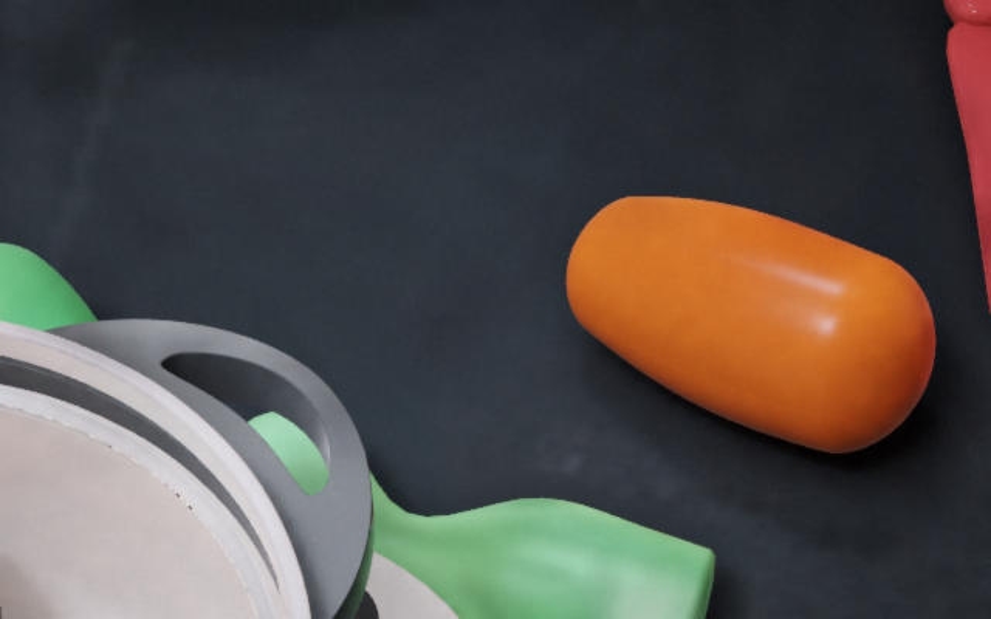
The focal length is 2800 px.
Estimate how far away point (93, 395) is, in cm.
33.9
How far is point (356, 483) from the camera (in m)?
0.328
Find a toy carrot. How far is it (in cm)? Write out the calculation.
Position in the image: (680, 288)
Edge pixels: (571, 250), (927, 383)
Size in pixels = sqrt((927 - 571)^2 + (383 - 250)^2) = 380 px
Real size: about 6.0 cm
Distance from the camera = focal length * real size / size in pixels = 2800 * 6.0 / 380 = 44.2 cm
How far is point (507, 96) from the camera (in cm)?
50.0
